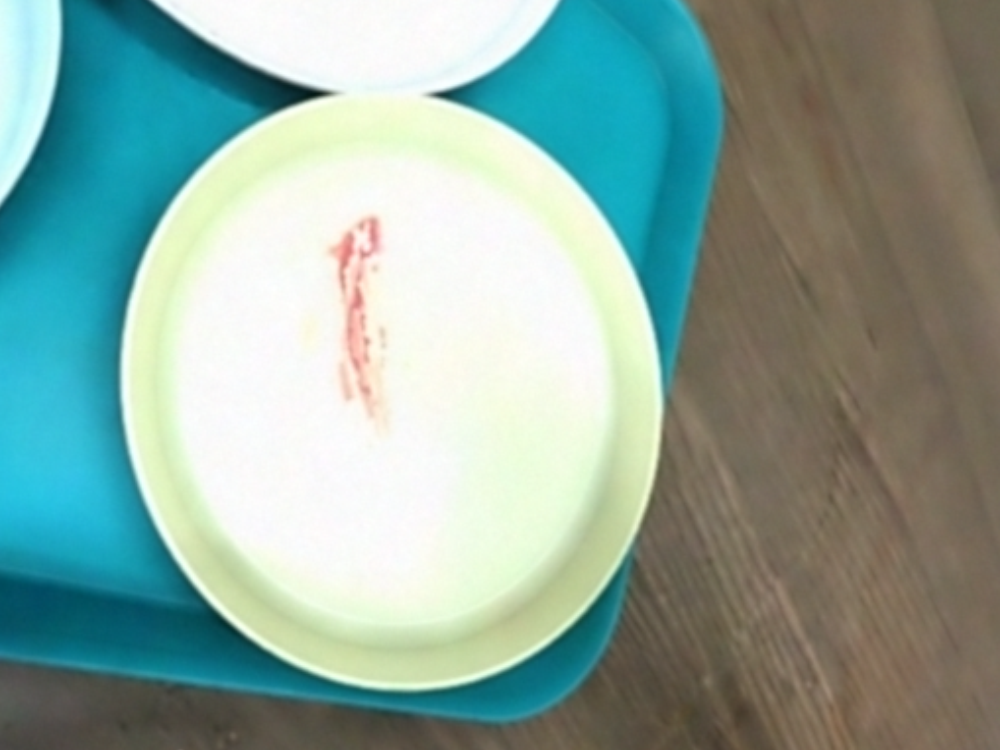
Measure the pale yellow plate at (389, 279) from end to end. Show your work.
True size ≈ 18.3 cm
Endpoints: (391, 92), (391, 689)
Apparent size = 689 - 92 = 597 px
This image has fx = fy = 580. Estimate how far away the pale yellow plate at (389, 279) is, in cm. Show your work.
Depth = focal length × true size / apparent size = 580 × 18.3 / 597 = 17.8 cm
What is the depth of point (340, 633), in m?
0.179
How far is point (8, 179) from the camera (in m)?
0.129
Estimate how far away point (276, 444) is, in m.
0.175
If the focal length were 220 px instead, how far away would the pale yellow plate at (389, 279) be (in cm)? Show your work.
Depth = focal length × true size / apparent size = 220 × 18.3 / 597 = 6.7 cm
